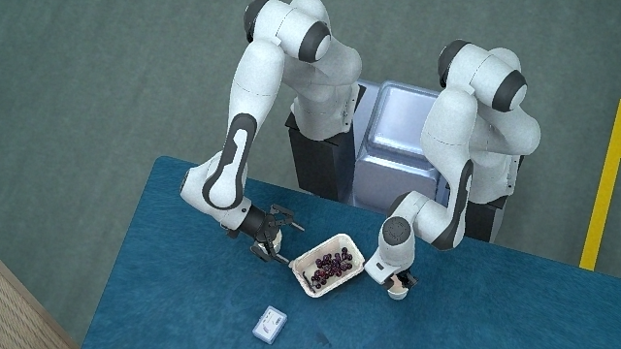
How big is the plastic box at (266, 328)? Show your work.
Physical span ≈ 9.2 cm
Edge pixels: (260, 339), (279, 310)
Span in the image = √((279 − 260)² + (339 − 310)²) = 35 px
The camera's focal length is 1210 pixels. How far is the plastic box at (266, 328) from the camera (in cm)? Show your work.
Distance from the camera = focal length × physical span ÷ span in the image = 1210 × 9.2 ÷ 35 = 318.1 cm
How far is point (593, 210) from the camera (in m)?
4.148
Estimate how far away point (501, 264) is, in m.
3.312
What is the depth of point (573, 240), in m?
4.111
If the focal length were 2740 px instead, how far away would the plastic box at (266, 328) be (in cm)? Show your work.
Distance from the camera = focal length × physical span ÷ span in the image = 2740 × 9.2 ÷ 35 = 720.2 cm
